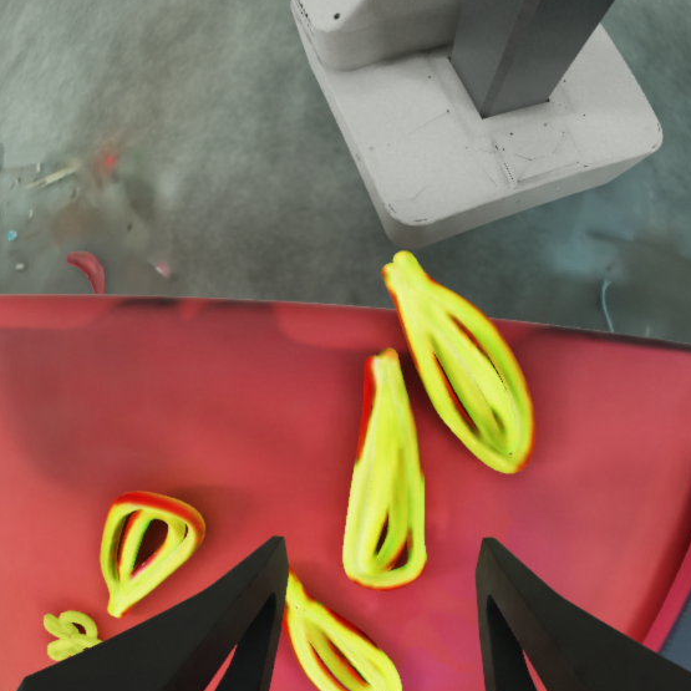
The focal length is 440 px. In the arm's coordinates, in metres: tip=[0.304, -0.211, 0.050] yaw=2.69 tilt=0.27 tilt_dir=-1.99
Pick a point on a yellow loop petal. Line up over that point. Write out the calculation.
Yellow loop petal: pixel (381, 443)
Going straight down, the gripper lands at: (383, 526)
Gap right in the image ≈ -0.002 m
Gap up in the image ≈ 0.025 m
Image right, in the arm's axes = (cos(yaw), sin(yaw)) = (cos(2.69), sin(2.69)) = (-0.900, 0.436)
Image up, in the arm's axes = (-sin(yaw), cos(yaw)) = (-0.436, -0.900)
Move = gap right × image right + gap up × image up = -0.002 × (-0.900, 0.436) + 0.025 × (-0.436, -0.900) = (-0.009, -0.023) m
New position = tip + move = (0.304, -0.211) + (-0.009, -0.023) = (0.295, -0.234) m
Length of the move = √((-0.009)² + (-0.023)²) = 0.025 m
Lined up already (within 0.02 m)? 0.025 ≥ 0.02, so no
